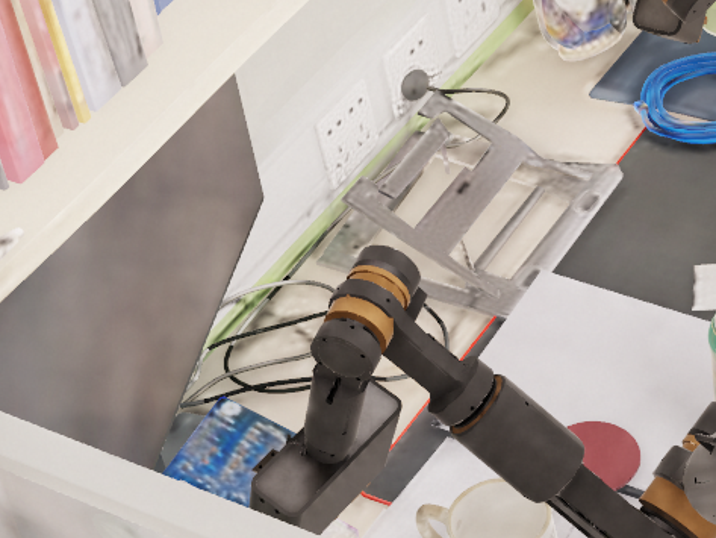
Say whether the grey laptop stand at pixel column 585, row 178 is located less than 1.1 metres from the camera that shot this.
[a] No
[b] Yes
a
Report the depth value at the spot at column 625, row 435.
[a] 2.2 metres
[b] 4.8 metres
[c] 1.0 metres
a
Which is closer to the camera if you compare the spot at column 625, row 409 and the spot at column 557, row 475?
[a] the spot at column 625, row 409
[b] the spot at column 557, row 475
b
How far apart are the spot at column 445, row 370 and the grey laptop stand at pixel column 585, row 178 in real space, point to point?
[a] 0.7 metres
[b] 1.1 metres
a
Need depth of the spot at column 445, row 370 from the camera.
[a] 1.8 metres
[b] 0.9 metres
a
Please tell me the depth of the spot at column 639, row 299 as seen from the camera.
[a] 4.8 metres
[b] 2.3 metres
[c] 20.3 metres
[d] 9.8 metres
b
depth of the spot at column 170, row 214
[a] 2.1 metres
[b] 3.7 metres
[c] 1.1 metres
[d] 0.6 metres
a
I'm checking: the spot at column 168, row 267 further than 3.4 metres from the camera?
[a] Yes
[b] No
b
